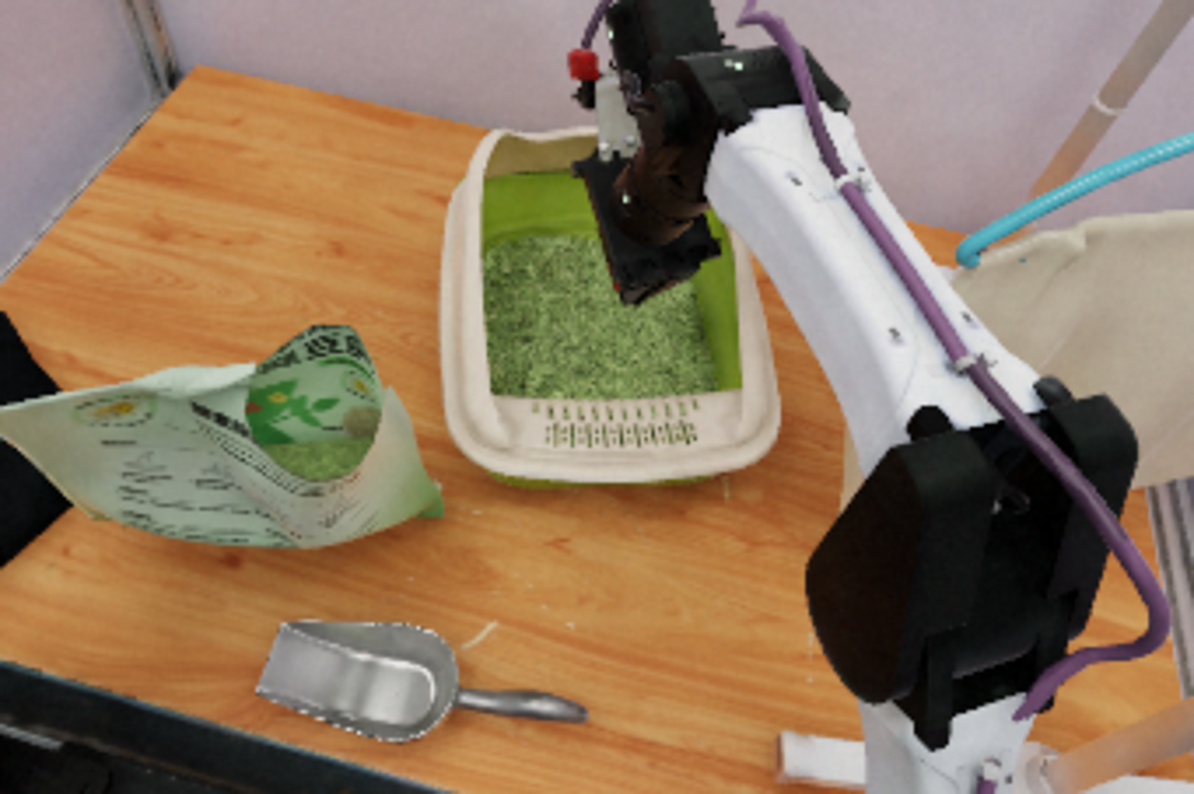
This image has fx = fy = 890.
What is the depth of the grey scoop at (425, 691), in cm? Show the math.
Actual span ≈ 7.2 cm
Endpoints: (409, 740), (443, 640)
Span in the image = √((443 - 409)² + (740 - 640)²) = 106 px
Distance from the camera = focal length · actual span / span in the image = 890 · 7.2 / 106 = 60.5 cm
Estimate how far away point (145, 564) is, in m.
0.703
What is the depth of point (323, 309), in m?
0.876
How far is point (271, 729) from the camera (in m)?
0.636
